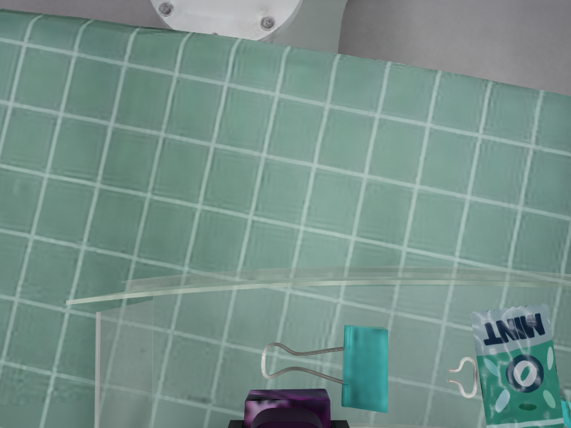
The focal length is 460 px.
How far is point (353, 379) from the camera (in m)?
0.194
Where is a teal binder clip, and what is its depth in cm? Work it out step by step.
Position in the image: (371, 377)
Edge pixels: (261, 362), (388, 370)
Span in the image = sqrt((388 - 261)^2 + (370 - 362)^2) = 127 px
Real span: about 5.3 cm
Distance = focal length * real span / span in the image = 460 * 5.3 / 127 = 19.2 cm
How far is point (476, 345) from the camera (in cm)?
19.6
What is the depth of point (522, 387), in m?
0.192
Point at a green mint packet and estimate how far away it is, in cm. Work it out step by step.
Position in the image: (508, 365)
Edge pixels: (479, 375), (556, 364)
Span in the image = sqrt((556 - 479)^2 + (375 - 364)^2) = 78 px
Real span: about 3.3 cm
Distance = focal length * real span / span in the image = 460 * 3.3 / 78 = 19.5 cm
